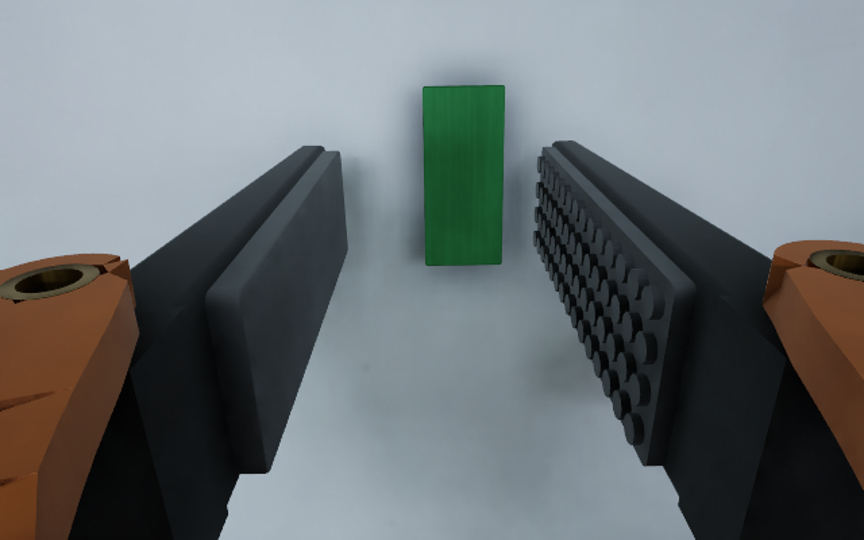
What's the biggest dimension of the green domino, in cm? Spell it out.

four centimetres

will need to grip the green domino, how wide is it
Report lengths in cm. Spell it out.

two centimetres

